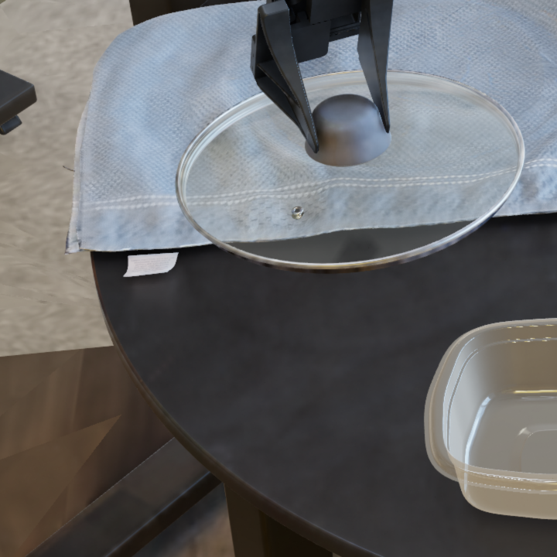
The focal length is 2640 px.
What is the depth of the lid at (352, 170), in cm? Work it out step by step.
True span ≈ 26.7 cm
Endpoints: (175, 193), (525, 149)
Apparent span = √((525 − 175)² + (193 − 149)²) = 353 px
Depth = focal length × true span / apparent span = 2640 × 26.7 / 353 = 199.7 cm
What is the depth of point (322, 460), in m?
1.84
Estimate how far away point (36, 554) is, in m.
2.79
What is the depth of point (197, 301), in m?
2.00
